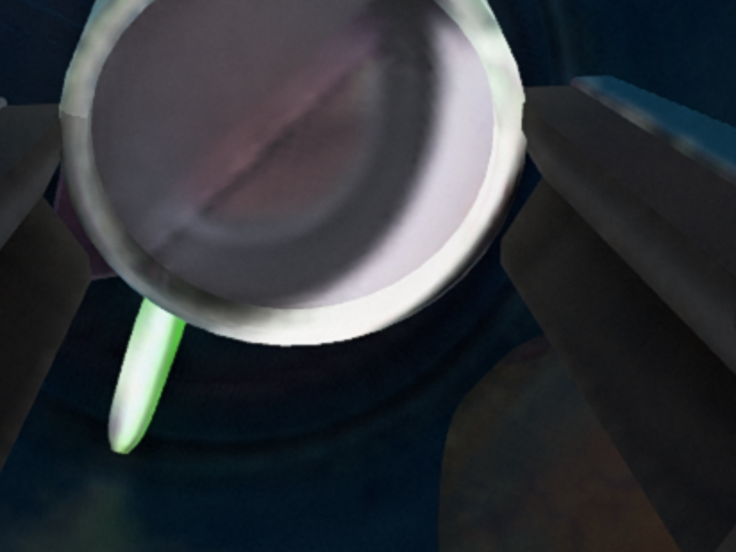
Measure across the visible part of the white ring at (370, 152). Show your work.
Actual size: about 4.7 cm
Edge pixels: (76, 216), (494, 17)
Apparent size = sqrt((494 - 76)^2 + (216 - 17)^2) = 463 px
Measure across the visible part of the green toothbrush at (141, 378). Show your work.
Actual size: about 1.1 cm
Edge pixels: (121, 371), (162, 386)
Apparent size = sqrt((162 - 121)^2 + (386 - 371)^2) = 44 px
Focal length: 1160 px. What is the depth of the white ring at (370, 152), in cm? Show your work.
Distance from the camera = focal length * actual size / apparent size = 1160 * 4.7 / 463 = 11.8 cm
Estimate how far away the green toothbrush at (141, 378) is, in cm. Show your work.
Distance from the camera = focal length * actual size / apparent size = 1160 * 1.1 / 44 = 29.0 cm
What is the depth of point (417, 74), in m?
0.119
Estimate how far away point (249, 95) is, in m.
0.119
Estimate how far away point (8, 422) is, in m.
0.090
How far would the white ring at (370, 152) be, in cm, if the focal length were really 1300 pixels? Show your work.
Distance from the camera = focal length * actual size / apparent size = 1300 * 4.7 / 463 = 13.2 cm
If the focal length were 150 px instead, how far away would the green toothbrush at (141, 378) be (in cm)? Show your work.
Distance from the camera = focal length * actual size / apparent size = 150 * 1.1 / 44 = 3.8 cm
